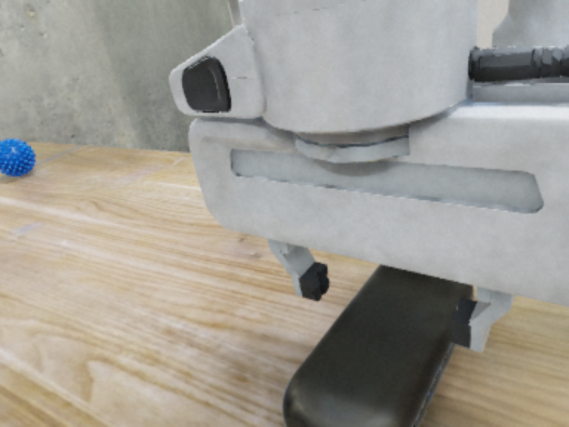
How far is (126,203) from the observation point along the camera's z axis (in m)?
0.554

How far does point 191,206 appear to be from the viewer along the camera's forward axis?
1.675ft

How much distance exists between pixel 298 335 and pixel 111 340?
14.3 centimetres

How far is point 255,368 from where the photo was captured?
27.3cm

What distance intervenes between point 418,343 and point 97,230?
40.1cm

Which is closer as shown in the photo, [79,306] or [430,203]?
[430,203]

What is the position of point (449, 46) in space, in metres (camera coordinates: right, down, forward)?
(0.053, -0.054, 0.138)

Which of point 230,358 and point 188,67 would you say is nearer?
point 188,67

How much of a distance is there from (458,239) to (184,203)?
0.402m

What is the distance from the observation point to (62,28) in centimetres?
103.3

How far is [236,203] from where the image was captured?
23.7 cm

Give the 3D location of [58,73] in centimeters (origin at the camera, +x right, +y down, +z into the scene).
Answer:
(-54.7, -33.9, 103.9)

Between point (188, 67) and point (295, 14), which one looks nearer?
point (295, 14)

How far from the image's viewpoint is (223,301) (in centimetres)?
33.9

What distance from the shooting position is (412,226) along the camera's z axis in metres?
0.178

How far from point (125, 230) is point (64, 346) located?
18.0 centimetres

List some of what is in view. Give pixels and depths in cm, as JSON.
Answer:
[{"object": "blue spiky ball", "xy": [3, 157], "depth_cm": 70.9}]

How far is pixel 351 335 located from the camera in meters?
0.236
